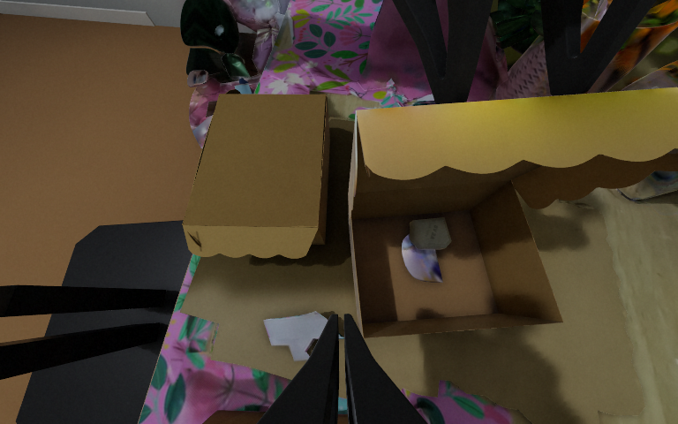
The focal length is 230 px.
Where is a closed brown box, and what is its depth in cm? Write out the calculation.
Location: (258, 189)
Endpoints: (196, 172), (328, 178)
Size in pixels = √((328 − 196)² + (178 − 172)²) = 132 px
True size ≈ 11.9 cm
Distance from the camera = focal length × true size / size in pixels = 230 × 11.9 / 132 = 20.7 cm
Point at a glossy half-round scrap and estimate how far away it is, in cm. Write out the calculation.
Location: (415, 262)
Endpoints: (404, 263), (436, 255)
Size in pixels = √((436 − 404)² + (263 − 255)²) = 33 px
True size ≈ 3.5 cm
Distance from the camera = focal length × true size / size in pixels = 230 × 3.5 / 33 = 24.4 cm
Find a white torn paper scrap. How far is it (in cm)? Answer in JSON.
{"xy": [285, 331], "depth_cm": 21.1}
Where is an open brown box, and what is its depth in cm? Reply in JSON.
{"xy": [468, 152], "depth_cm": 8.2}
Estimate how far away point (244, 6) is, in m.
1.072
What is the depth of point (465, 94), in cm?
9.0
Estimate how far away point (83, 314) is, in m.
0.700
